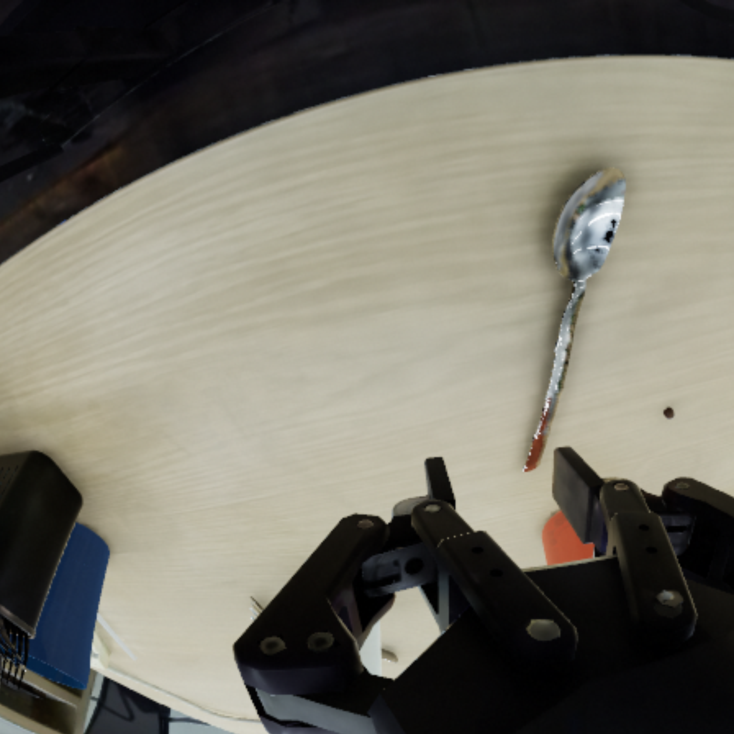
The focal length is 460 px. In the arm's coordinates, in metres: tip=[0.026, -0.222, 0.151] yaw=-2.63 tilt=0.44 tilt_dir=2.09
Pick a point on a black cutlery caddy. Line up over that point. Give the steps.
Black cutlery caddy: pixel (5, 541)
Going straight down, the gripper lands at: (475, 377)
Error right in the image ≈ -0.276 m
Error up in the image ≈ -0.039 m
Image right, in the arm's axes = (cos(yaw), sin(yaw)) = (cos(-2.63), sin(-2.63)) = (-0.872, -0.490)
Image up, in the arm's axes = (-sin(yaw), cos(yaw)) = (0.490, -0.872)
Move = error right × image right + error up × image up = -0.276 × (-0.872, -0.490) + (-0.039) × (0.490, -0.872) = (0.222, 0.169) m
Target = tip + move = (0.026, -0.222) + (0.222, 0.169) = (0.248, -0.053) m
Distance to move = √(0.222² + 0.169²) = 0.279 m
Lined up before the move (within 0.02 m)? 0.279 ≥ 0.02, so no
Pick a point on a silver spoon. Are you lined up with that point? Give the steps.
Silver spoon: pixel (577, 231)
Going straight down, the gripper lands at: (475, 377)
Error right in the image ≈ 0.042 m
Error up in the image ≈ 0.072 m
Image right, in the arm's axes = (cos(yaw), sin(yaw)) = (cos(-2.63), sin(-2.63)) = (-0.872, -0.490)
Image up, in the arm's axes = (-sin(yaw), cos(yaw)) = (0.490, -0.872)
Move = error right × image right + error up × image up = 0.042 × (-0.872, -0.490) + 0.072 × (0.490, -0.872) = (-0.001, -0.083) m
Target = tip + move = (0.026, -0.222) + (-0.001, -0.083) = (0.025, -0.305) m
Distance to move = √((-0.001)² + (-0.083)²) = 0.083 m
Lined up (within 0.02 m)? 0.083 ≥ 0.02, so no
